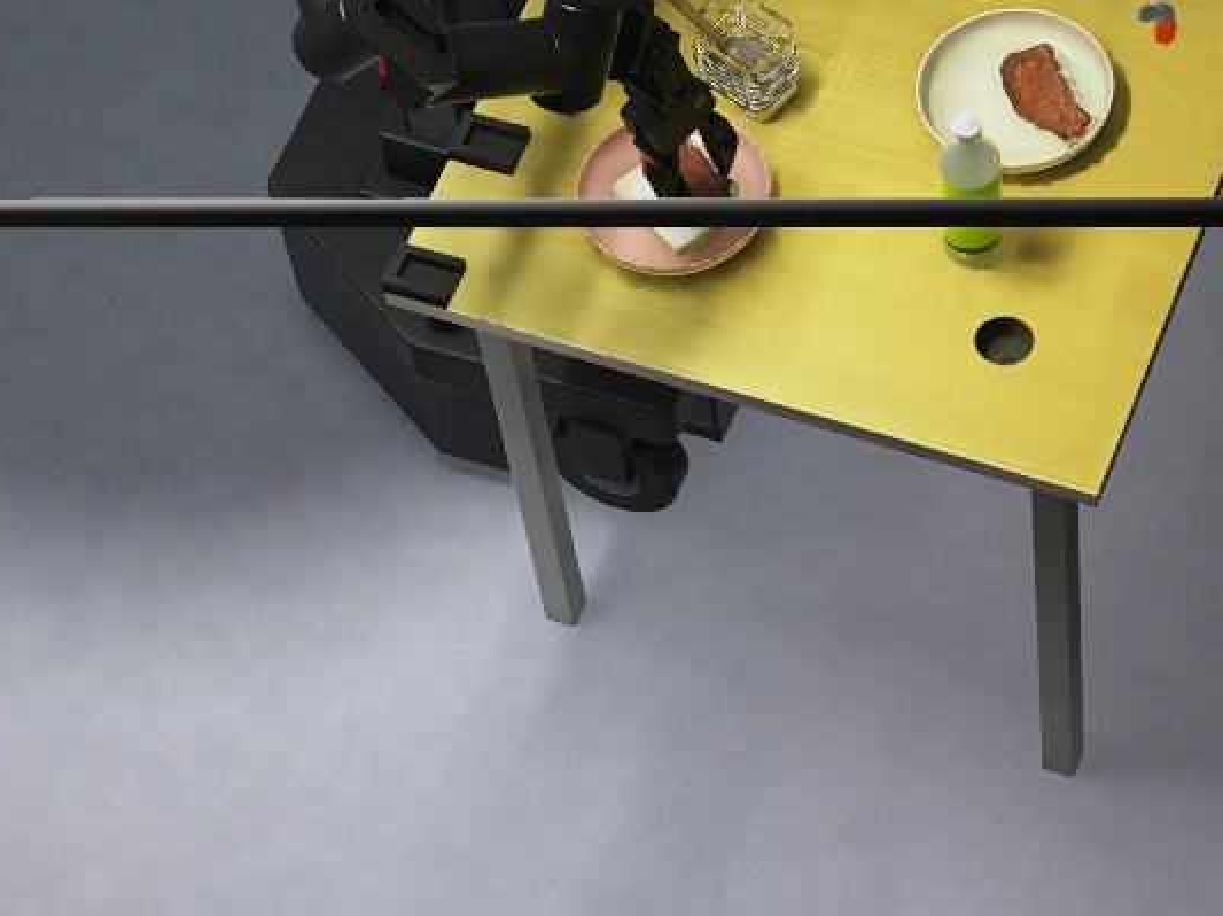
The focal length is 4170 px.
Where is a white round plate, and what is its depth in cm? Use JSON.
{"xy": [976, 51], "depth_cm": 451.3}
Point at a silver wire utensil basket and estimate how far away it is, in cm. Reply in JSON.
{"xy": [737, 95], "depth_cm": 447.9}
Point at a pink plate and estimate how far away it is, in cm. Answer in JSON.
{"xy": [648, 253], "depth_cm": 443.0}
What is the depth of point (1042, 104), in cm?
444.9
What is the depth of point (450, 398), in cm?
505.6
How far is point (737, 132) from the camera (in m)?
4.47
